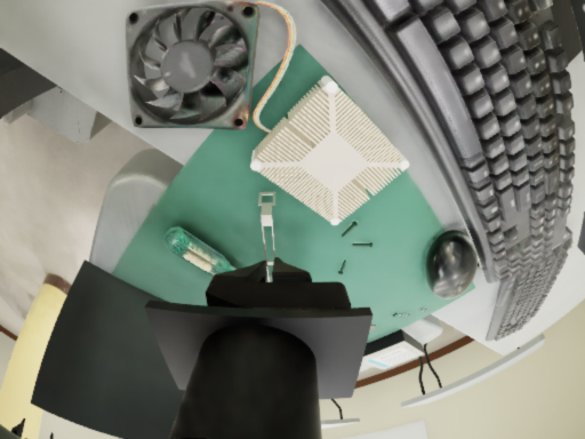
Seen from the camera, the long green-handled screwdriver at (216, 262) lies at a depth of 9 inches.
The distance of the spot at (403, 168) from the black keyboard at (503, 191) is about 4 inches.
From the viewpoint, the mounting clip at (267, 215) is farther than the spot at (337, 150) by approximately 1 inch.
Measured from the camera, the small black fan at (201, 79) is 5 inches away.
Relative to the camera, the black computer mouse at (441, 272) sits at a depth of 10 inches.
